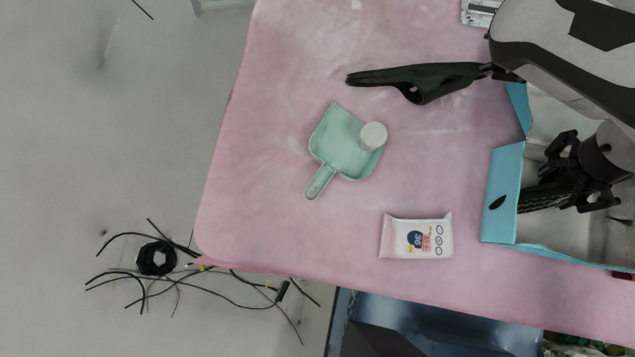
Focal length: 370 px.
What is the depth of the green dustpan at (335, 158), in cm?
70.1
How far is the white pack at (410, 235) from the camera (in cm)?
68.8
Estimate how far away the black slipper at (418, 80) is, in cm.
74.0
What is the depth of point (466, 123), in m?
0.777
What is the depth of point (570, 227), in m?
0.772
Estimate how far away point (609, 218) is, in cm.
77.9
